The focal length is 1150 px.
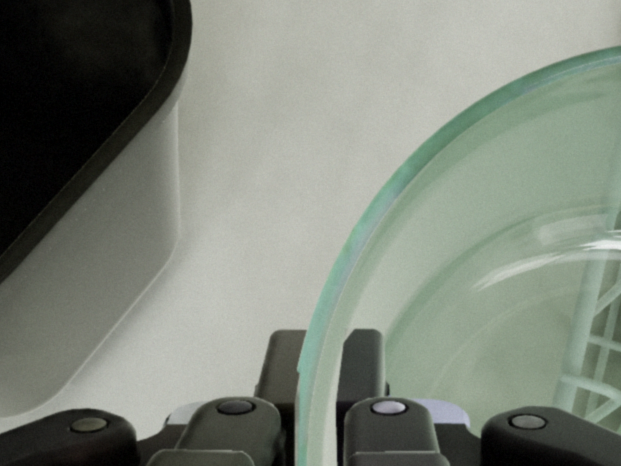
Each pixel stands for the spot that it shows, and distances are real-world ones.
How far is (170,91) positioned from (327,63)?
0.195 m

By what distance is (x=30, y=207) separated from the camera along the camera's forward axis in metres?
0.436

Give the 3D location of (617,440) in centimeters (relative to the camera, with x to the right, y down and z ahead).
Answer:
(3.8, 2.6, 14.1)

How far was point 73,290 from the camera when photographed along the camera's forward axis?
33.2cm

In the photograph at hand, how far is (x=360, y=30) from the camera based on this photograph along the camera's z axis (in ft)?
1.549

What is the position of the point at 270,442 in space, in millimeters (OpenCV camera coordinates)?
(-5, 27, 147)

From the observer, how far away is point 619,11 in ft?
1.583

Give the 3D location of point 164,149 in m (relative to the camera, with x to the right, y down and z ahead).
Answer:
(-0.041, -0.023, 0.322)

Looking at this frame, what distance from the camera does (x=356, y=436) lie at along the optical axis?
14.6 cm

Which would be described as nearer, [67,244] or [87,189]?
[87,189]

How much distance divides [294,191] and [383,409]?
297mm

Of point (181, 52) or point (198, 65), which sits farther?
point (198, 65)

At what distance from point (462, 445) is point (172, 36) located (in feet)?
0.564

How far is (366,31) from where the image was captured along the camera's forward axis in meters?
0.472

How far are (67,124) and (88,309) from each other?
4.00 inches

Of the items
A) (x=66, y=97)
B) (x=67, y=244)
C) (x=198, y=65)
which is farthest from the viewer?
(x=198, y=65)

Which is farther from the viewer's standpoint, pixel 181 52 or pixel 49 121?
pixel 49 121

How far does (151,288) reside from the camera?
430mm

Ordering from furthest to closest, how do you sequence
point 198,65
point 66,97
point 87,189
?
point 198,65 > point 66,97 > point 87,189

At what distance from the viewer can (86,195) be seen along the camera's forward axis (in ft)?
0.891

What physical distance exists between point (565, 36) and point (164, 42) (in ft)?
0.729

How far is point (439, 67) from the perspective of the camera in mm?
469

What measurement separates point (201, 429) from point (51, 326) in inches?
7.73
